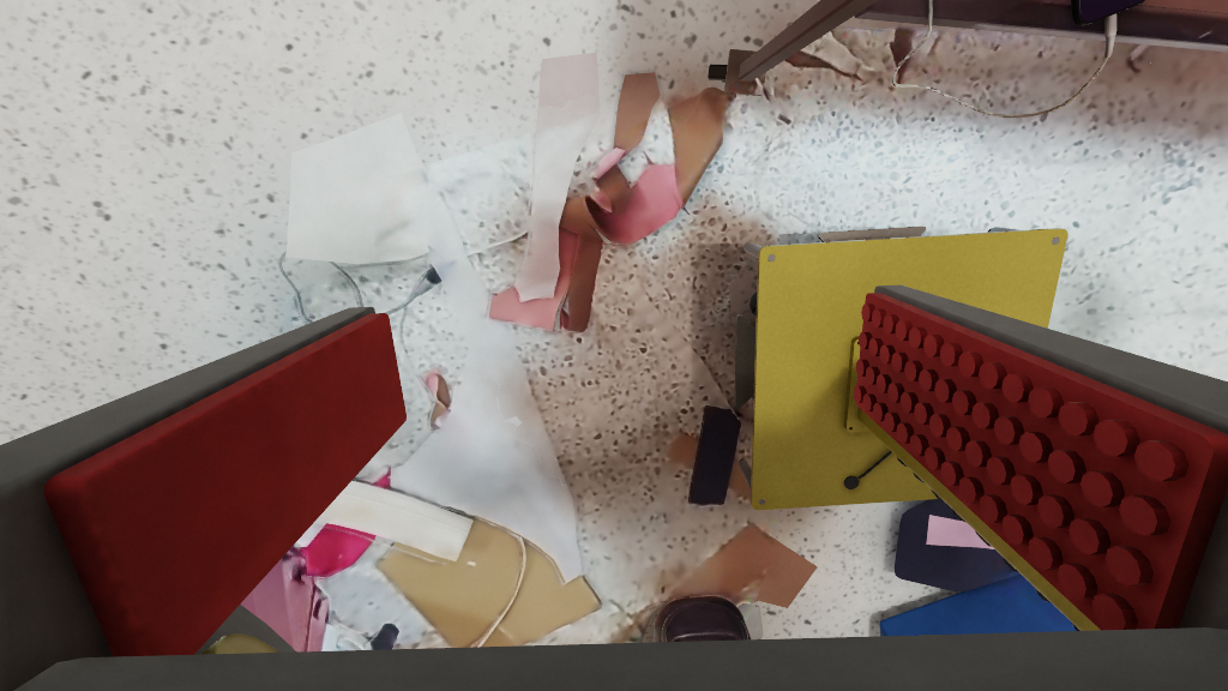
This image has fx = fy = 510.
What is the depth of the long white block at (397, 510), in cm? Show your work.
True size ≈ 11.1 cm
Endpoints: (389, 539), (402, 494)
Apparent size = √((402 − 389)² + (539 − 494)²) = 47 px
Distance = focal length × true size / apparent size = 510 × 11.1 / 47 = 120.4 cm
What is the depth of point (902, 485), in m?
0.97
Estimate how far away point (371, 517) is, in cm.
123.0
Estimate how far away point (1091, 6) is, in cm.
54.2
